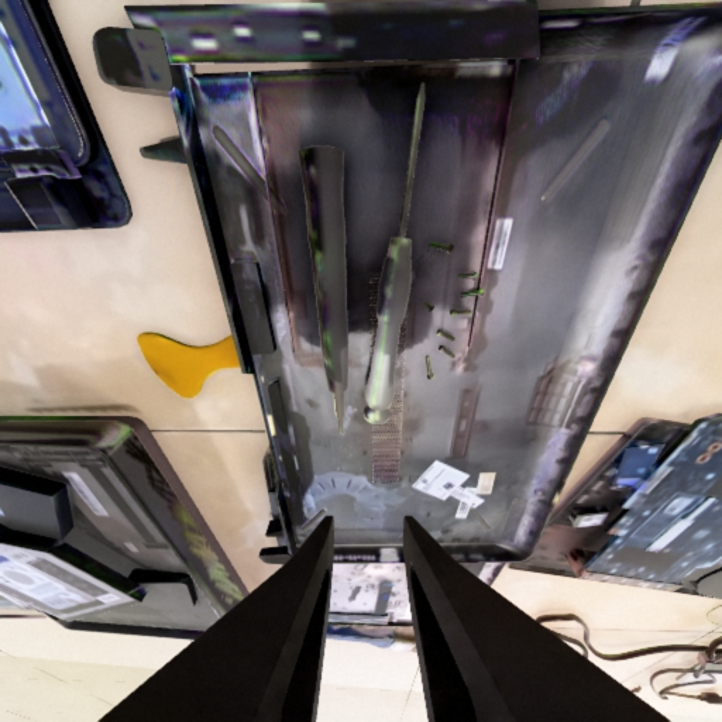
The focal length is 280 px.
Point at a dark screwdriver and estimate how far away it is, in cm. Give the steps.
Location: (325, 210)
Edges: (320, 145), (326, 379)
Size in pixels = sqrt((326 - 320)^2 + (379 - 145)^2) = 234 px
Real size ≈ 10.7 cm
Depth = focal length * real size / size in pixels = 280 * 10.7 / 234 = 12.8 cm
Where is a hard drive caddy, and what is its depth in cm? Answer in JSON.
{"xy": [69, 594], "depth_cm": 26.7}
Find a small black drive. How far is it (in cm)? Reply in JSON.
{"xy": [31, 494], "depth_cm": 20.7}
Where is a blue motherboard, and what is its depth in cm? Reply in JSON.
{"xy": [649, 537], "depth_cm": 25.1}
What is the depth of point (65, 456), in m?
0.202
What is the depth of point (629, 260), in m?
0.140
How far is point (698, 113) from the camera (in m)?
0.113
